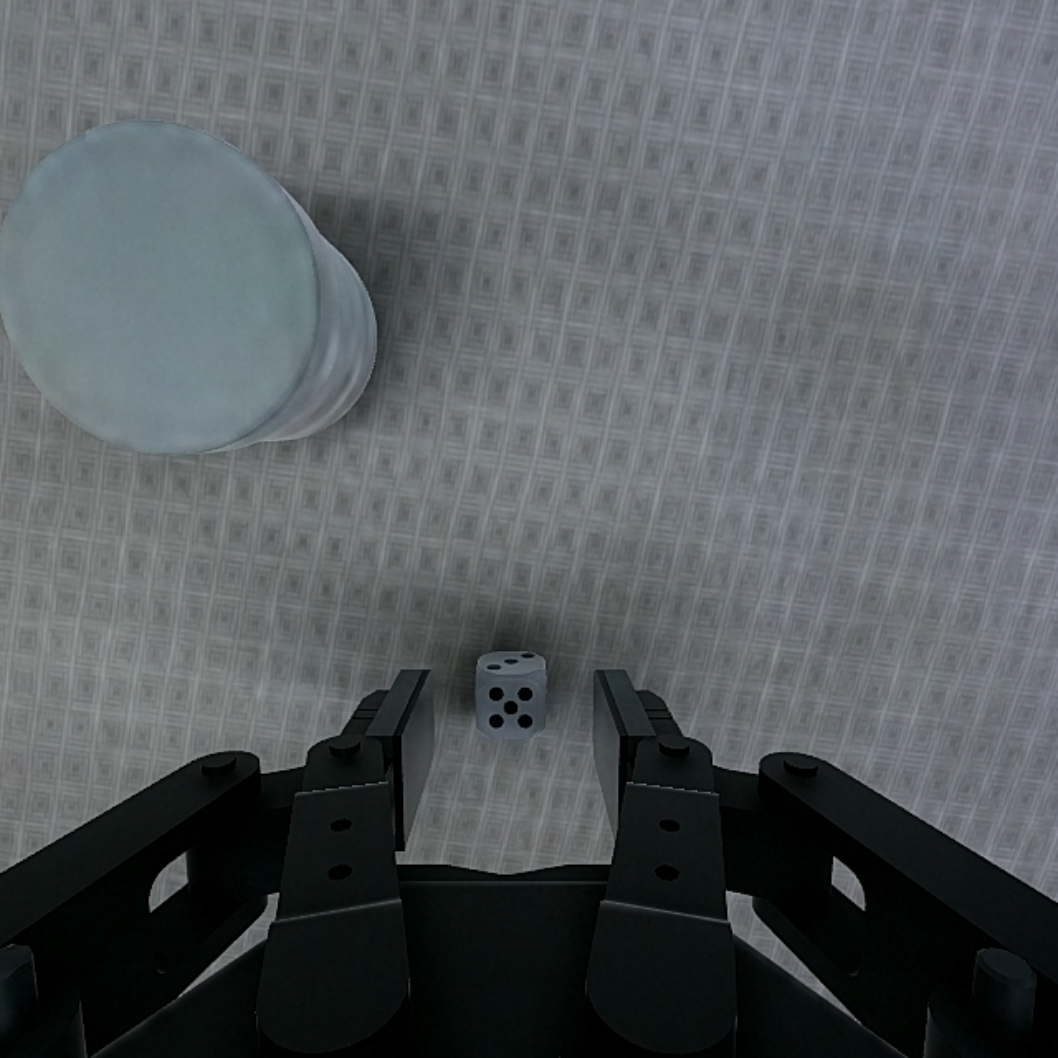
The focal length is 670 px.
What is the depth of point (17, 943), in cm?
7.0
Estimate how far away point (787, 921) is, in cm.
9.9
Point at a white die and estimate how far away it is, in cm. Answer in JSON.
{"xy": [518, 676], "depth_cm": 15.4}
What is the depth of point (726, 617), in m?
0.17
